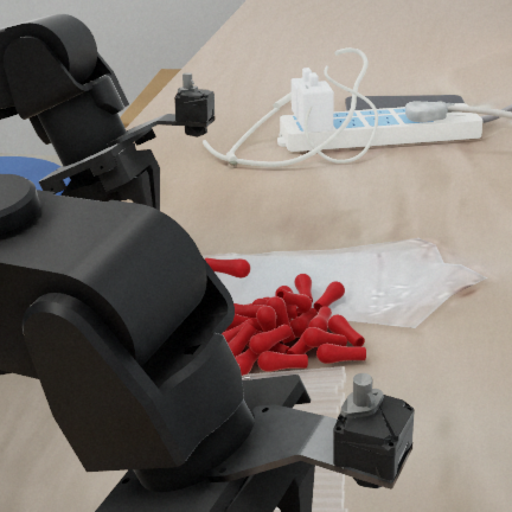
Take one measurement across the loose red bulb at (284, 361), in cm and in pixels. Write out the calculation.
True size ≈ 3.8 cm
Opposite edges: (257, 361), (307, 361)
Size in pixels = 307 − 257 = 50 px
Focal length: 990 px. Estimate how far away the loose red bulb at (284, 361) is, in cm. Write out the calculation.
Distance from the camera = focal length × true size ÷ size in pixels = 990 × 3.8 ÷ 50 = 75.2 cm
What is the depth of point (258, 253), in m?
0.939
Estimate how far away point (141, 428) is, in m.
0.387
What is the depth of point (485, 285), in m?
0.872
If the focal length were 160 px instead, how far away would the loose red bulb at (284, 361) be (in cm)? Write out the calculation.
Distance from the camera = focal length × true size ÷ size in pixels = 160 × 3.8 ÷ 50 = 12.2 cm
